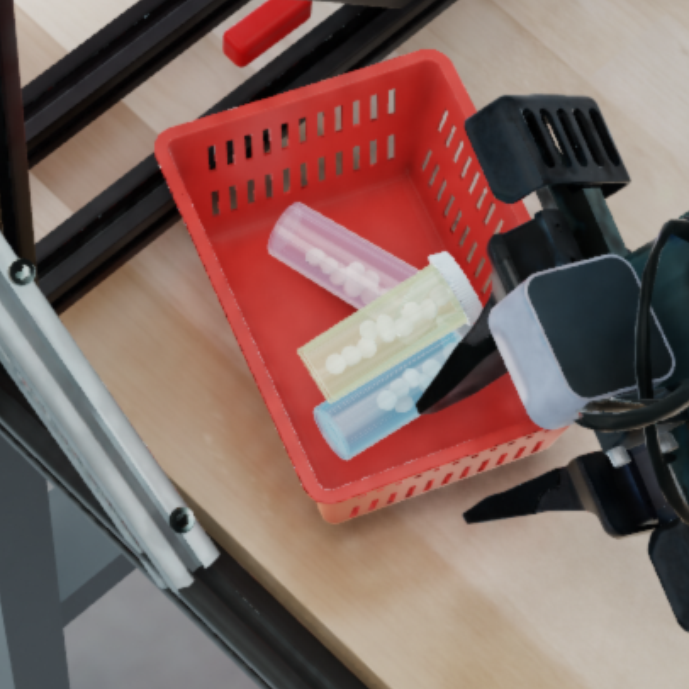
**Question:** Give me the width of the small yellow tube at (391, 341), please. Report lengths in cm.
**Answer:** Approximately 2.3 cm.

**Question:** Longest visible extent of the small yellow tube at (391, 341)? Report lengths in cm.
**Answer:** Approximately 5.7 cm.

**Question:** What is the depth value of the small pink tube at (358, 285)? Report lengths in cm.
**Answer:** It's 90.8 cm away.

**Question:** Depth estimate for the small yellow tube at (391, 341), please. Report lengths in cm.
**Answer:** It's 87.5 cm away.

